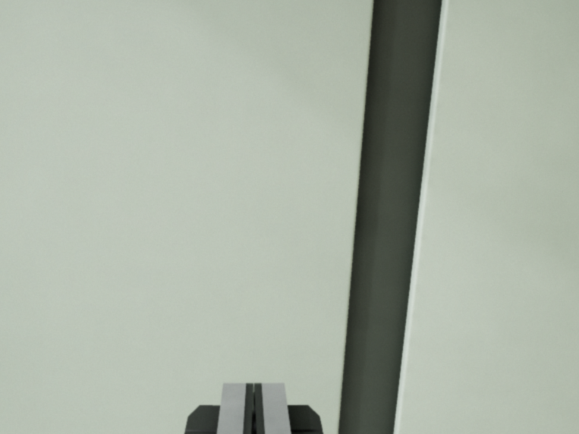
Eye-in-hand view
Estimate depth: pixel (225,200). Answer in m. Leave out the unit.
0.297
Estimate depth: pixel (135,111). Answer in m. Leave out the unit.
0.277
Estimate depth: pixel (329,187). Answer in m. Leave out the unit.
0.304
